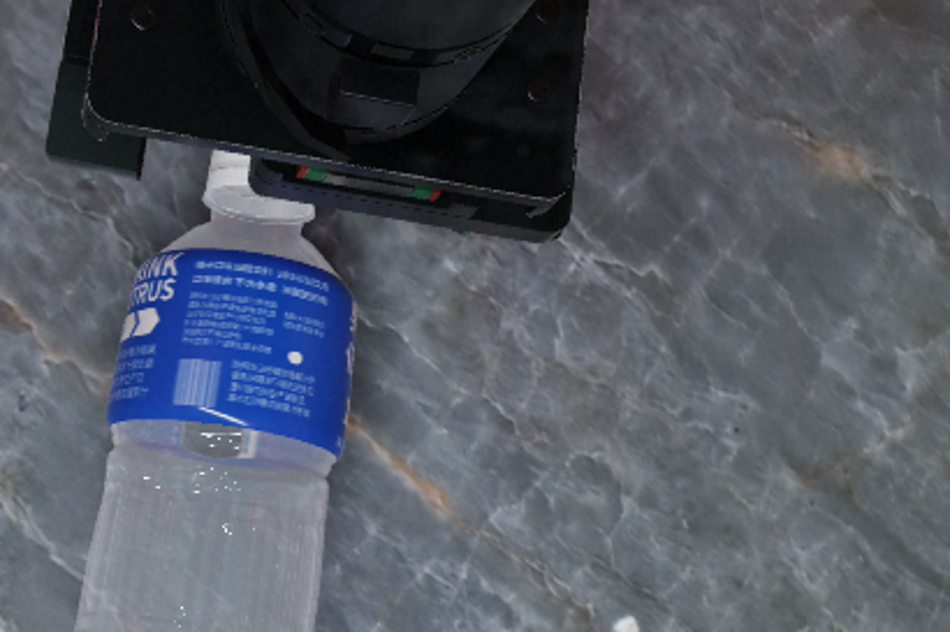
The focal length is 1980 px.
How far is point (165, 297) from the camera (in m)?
0.511
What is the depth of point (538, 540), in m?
0.571
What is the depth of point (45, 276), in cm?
56.1
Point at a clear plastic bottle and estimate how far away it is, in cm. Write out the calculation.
Pixel: (205, 596)
Edge pixels: (114, 441), (328, 473)
Apparent size = √((328 - 114)² + (473 - 441)²) = 216 px
True size ≈ 5.7 cm
Depth = focal length · true size / apparent size = 1980 · 5.7 / 216 = 52.2 cm
